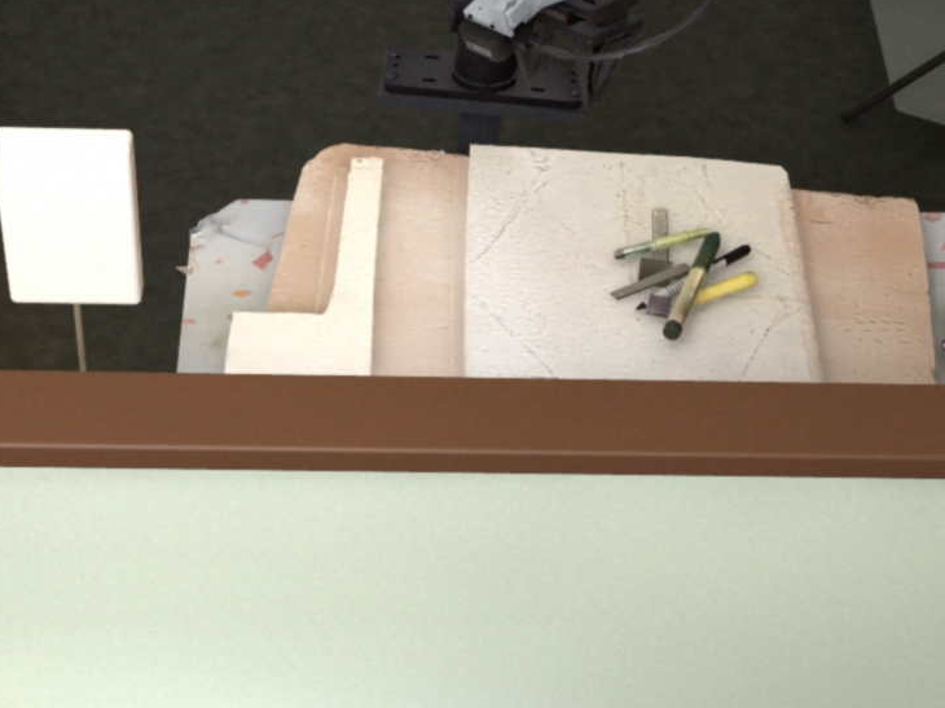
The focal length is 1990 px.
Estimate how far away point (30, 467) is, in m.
1.172
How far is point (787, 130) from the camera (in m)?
3.096
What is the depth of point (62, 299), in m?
1.147
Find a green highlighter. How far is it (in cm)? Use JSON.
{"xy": [650, 246], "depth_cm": 175.0}
